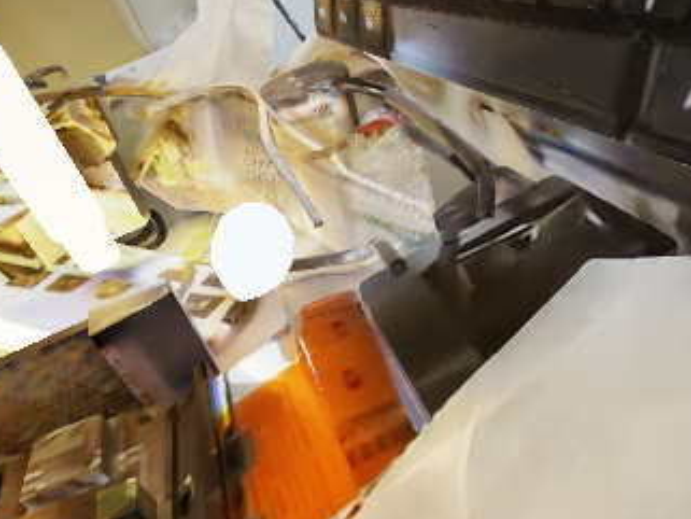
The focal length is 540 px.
Question: How far into the scene is the surface at (173, 57), counting from the camera, in m?
Answer: Looks like 0.311 m.

Question: Depth-wise, how much farther is the surface at (444, 315) than the surface at (605, 67), in m?
Answer: Depth difference is 0.033 m.

Question: Which of the surface at (313, 117) and the surface at (278, 464) is the camera farther from?
Answer: The more distant is the surface at (313, 117).

Question: Please estimate how far the surface at (173, 57) lies from the surface at (248, 89). [m]
Answer: ~0.093 m

